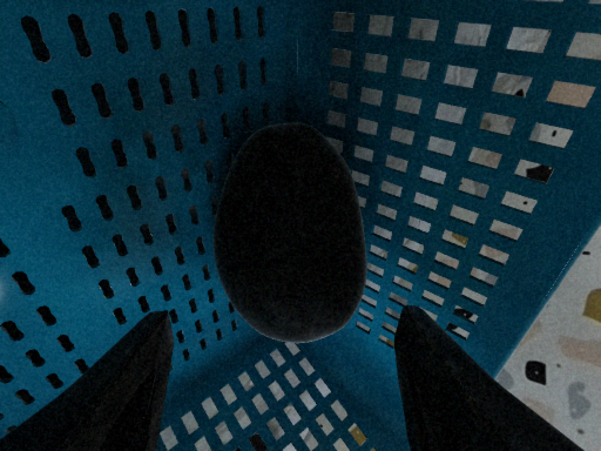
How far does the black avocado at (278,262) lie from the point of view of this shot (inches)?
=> Looks like 4 inches.
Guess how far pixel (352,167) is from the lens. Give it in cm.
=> The camera is 13 centimeters from pixel (352,167).
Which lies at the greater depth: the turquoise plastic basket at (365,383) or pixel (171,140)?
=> That would be the turquoise plastic basket at (365,383).
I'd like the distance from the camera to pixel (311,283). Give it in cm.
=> I'd say 11 centimeters.
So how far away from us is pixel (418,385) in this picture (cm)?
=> Around 9 centimeters.
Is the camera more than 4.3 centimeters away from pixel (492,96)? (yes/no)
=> Yes
